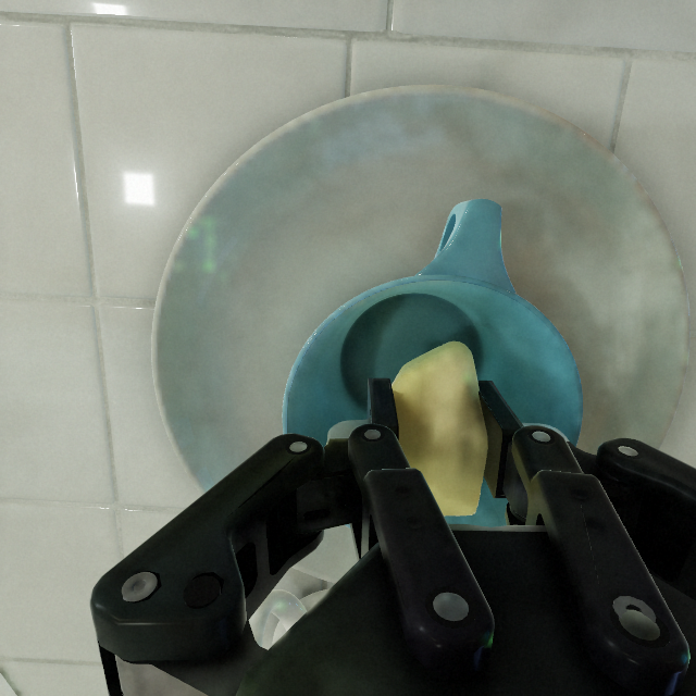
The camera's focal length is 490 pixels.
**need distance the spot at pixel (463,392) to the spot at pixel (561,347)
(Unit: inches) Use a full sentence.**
The distance separating the spot at pixel (463,392) and the spot at pixel (561,347) is roughly 1.4 in.

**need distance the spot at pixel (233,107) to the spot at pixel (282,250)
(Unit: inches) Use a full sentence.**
The distance separating the spot at pixel (233,107) and the spot at pixel (282,250) is roughly 2.4 in.

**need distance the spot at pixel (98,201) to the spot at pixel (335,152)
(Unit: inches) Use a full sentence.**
The distance separating the spot at pixel (98,201) and the spot at pixel (335,152) is roughly 4.2 in.

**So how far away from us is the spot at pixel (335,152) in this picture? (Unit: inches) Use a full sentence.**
The distance from the camera to the spot at pixel (335,152) is 7.5 in.

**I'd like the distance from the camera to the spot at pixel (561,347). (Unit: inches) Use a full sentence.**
From the viewpoint of this photo, the spot at pixel (561,347) is 6.1 in away.

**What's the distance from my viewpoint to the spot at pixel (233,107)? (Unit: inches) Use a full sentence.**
The camera depth at the spot at pixel (233,107) is 8.0 in.

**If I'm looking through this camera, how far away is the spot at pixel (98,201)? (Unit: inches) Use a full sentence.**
The distance from the camera to the spot at pixel (98,201) is 8.4 in.

